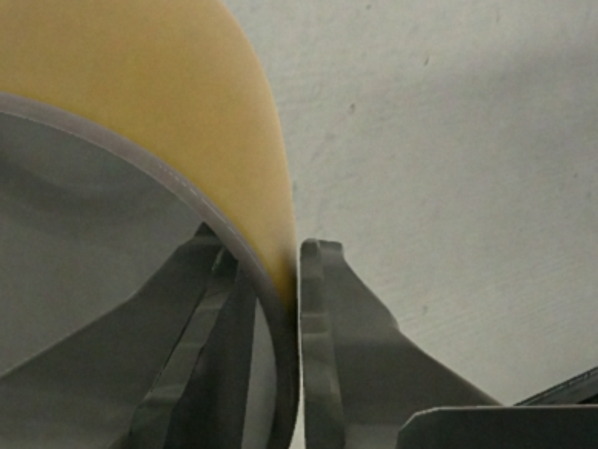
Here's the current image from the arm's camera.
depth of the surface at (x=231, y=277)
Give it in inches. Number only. 4.7
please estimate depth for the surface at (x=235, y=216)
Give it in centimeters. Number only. 12.1
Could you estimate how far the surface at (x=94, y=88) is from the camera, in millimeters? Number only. 119
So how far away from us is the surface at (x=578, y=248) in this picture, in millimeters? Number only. 574
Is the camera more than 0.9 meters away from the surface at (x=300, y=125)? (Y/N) N
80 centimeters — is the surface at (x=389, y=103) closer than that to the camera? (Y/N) Y
